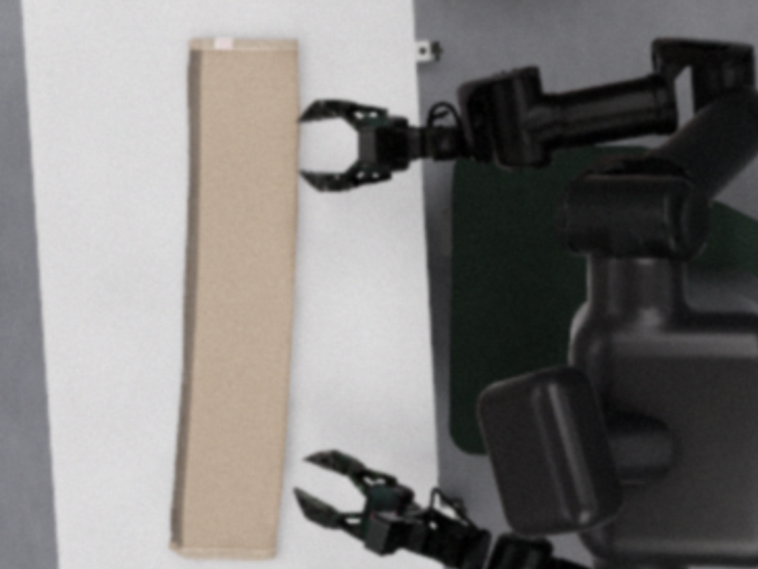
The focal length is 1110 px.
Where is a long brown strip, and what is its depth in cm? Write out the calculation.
Position in the image: (228, 249)
Endpoints: (226, 560), (246, 39)
Span in the image = √((246 − 226)² + (560 − 39)²) = 521 px
True span ≈ 79.7 cm
Depth = focal length × true span / span in the image = 1110 × 79.7 / 521 = 169.8 cm
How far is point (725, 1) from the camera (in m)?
2.41
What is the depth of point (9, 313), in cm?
255.3
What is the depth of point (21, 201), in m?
2.54
